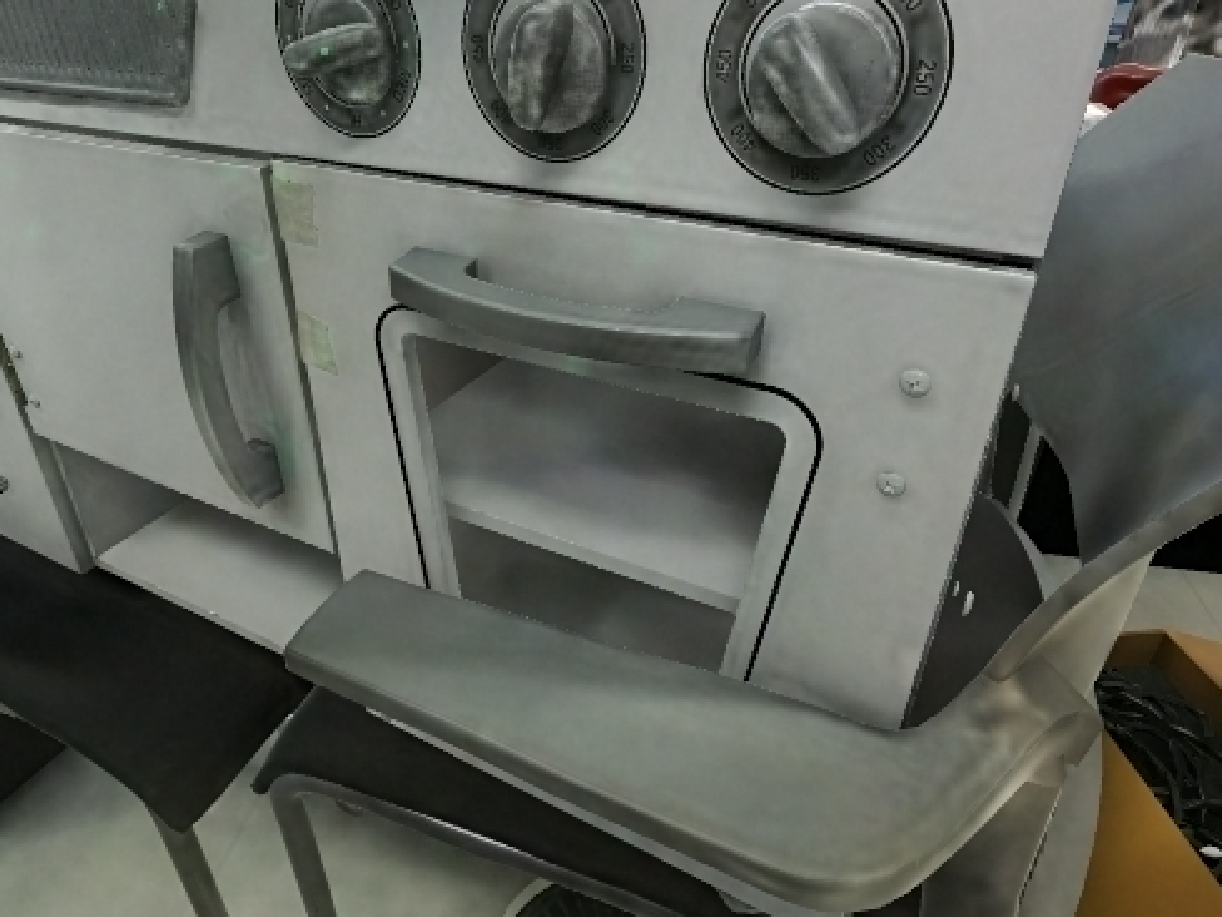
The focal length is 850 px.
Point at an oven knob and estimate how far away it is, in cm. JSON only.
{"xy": [845, 93], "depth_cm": 19.5}
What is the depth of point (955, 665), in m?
0.569
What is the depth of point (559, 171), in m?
0.255
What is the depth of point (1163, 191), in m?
0.509
